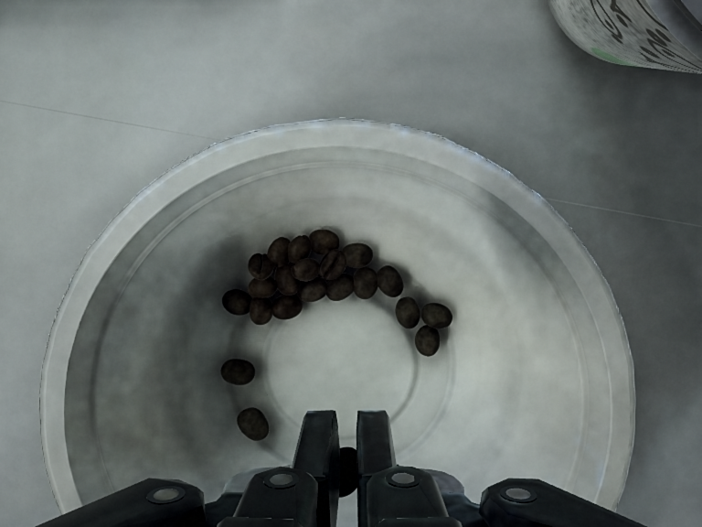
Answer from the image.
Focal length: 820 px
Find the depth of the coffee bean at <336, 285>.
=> Roughly 254 mm from the viewpoint.
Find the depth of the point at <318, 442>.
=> Roughly 161 mm from the viewpoint.
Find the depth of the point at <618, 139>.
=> Roughly 254 mm from the viewpoint.
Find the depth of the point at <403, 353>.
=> Roughly 263 mm from the viewpoint.
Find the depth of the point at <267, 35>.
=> Roughly 250 mm from the viewpoint.
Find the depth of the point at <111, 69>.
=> Roughly 252 mm from the viewpoint.
